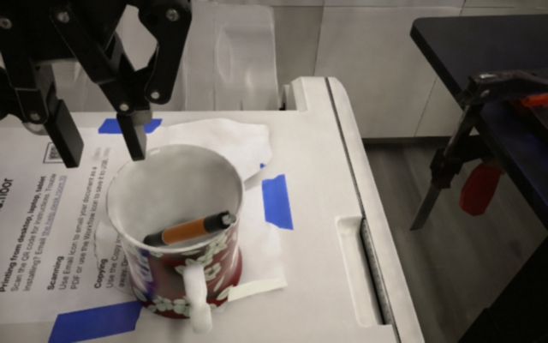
depth of the pen seen at (211, 220) - 275 millimeters.
depth of the point at (395, 341) - 341 millimeters.
depth of the point at (114, 43) - 239 millimeters.
depth of the point at (449, 128) - 1855 millimeters.
depth of the point at (371, 71) - 1617 millimeters.
depth of the point at (200, 160) - 340 millimeters.
